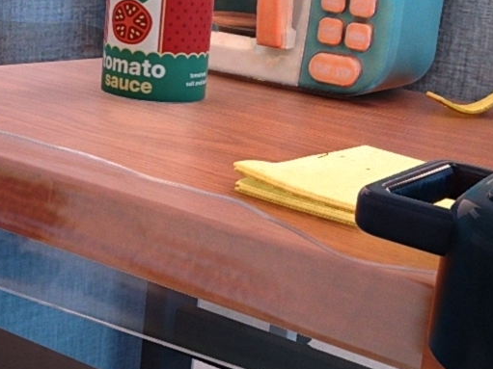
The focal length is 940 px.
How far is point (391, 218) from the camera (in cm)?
25.9
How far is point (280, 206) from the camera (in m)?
0.38
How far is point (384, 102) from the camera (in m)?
0.67
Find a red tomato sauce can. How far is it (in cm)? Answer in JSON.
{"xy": [147, 62], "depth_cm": 55.6}
